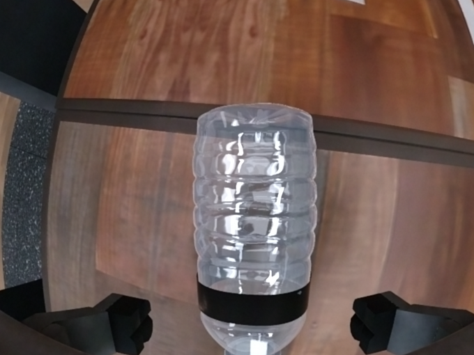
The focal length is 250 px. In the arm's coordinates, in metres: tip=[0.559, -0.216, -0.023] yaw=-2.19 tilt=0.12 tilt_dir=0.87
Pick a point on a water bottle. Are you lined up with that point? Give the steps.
Water bottle: pixel (249, 156)
Spot straight below the gripper: (255, 305)
Error right in the picture: about -0.002 m
Error up in the picture: about 0.062 m
Picture right, in the arm's axes = (cos(yaw), sin(yaw)) = (cos(-2.19), sin(-2.19)) = (-0.580, -0.814)
Picture up, in the arm's axes = (-sin(yaw), cos(yaw)) = (0.814, -0.580)
Move = error right * picture right + error up * picture up = -0.002 * (-0.580, -0.814) + 0.062 * (0.814, -0.580) = (0.052, -0.034) m
New position = tip + move = (0.559, -0.216) + (0.052, -0.034) = (0.611, -0.250) m
Length of the move = sqrt(0.052^2 + (-0.034)^2) = 0.062 m
Lined up (within 0.02 m)? 0.062 >= 0.02, so no
